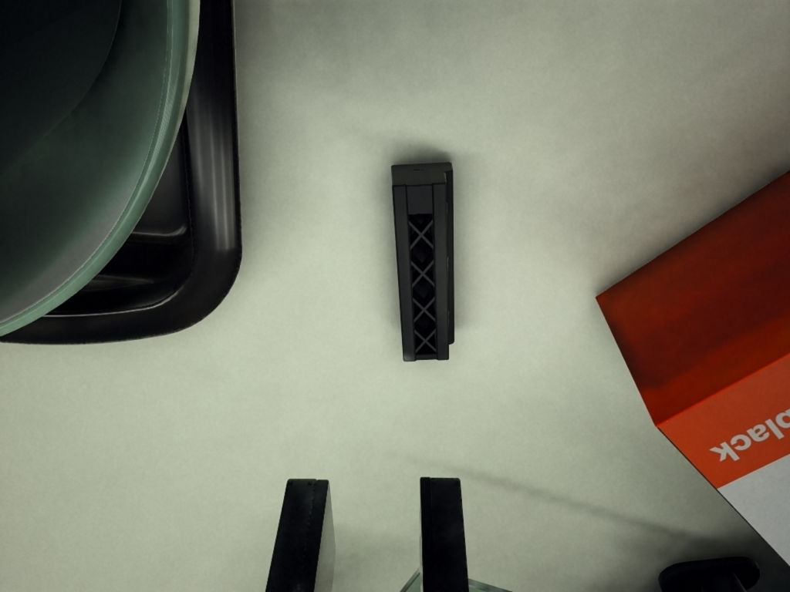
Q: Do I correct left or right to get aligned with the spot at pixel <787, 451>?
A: right
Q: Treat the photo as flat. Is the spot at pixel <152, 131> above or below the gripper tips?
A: above
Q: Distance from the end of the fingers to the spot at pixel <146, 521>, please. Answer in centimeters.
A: 22.4
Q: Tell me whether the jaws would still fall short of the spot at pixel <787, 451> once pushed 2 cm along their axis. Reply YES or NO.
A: YES
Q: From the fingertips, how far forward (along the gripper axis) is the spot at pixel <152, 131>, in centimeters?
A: 5.7
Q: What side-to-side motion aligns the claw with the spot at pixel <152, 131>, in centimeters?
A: 4.6 left
